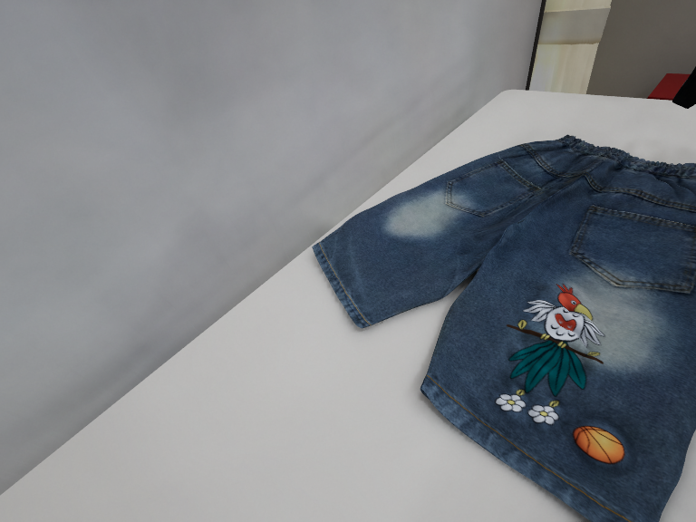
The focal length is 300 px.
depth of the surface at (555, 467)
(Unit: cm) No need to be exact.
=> 25
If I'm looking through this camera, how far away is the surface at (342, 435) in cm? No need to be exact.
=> 30
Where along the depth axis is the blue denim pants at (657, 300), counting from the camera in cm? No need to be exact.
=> 33
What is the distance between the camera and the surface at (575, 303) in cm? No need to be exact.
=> 34
